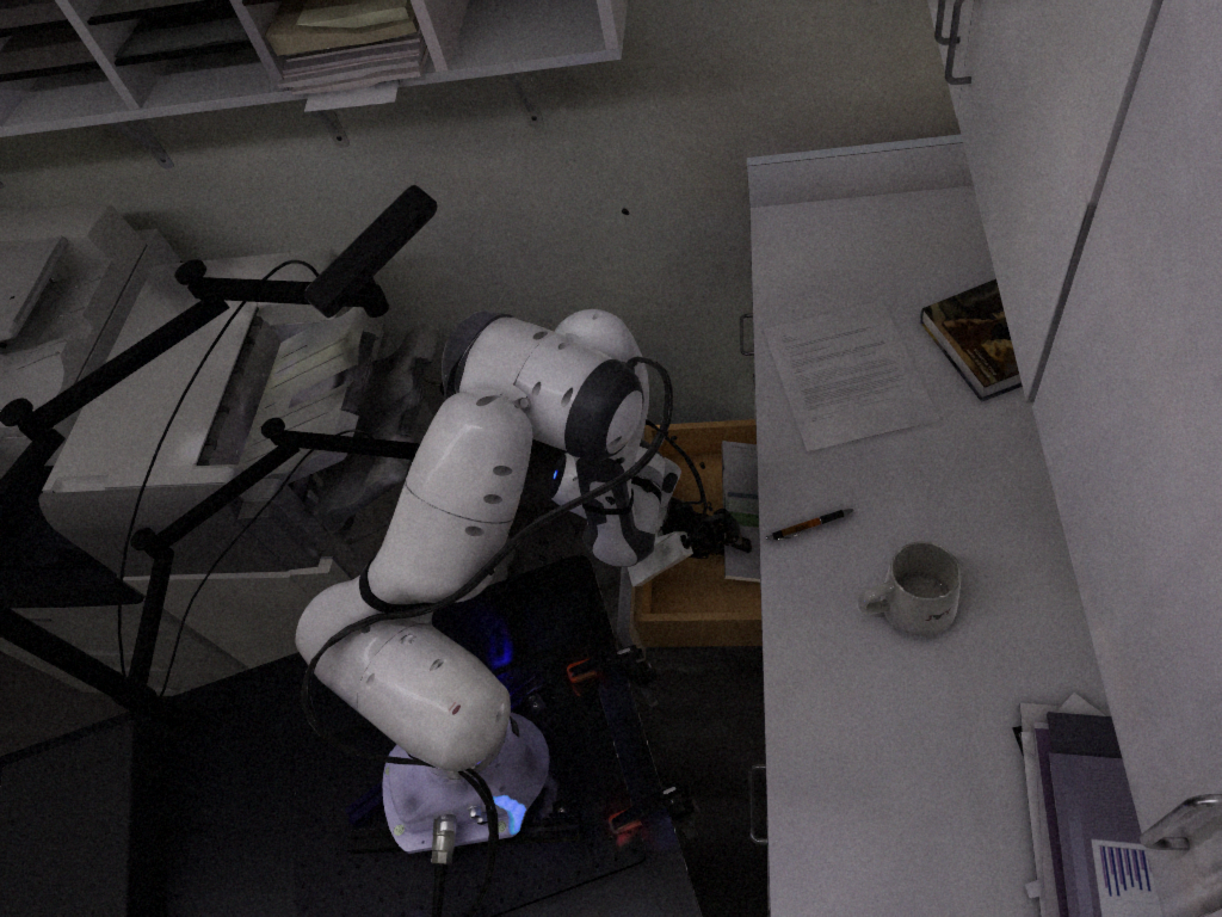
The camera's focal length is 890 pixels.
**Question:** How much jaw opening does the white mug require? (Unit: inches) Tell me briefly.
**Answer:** About 4.0 inches, judging by the image.

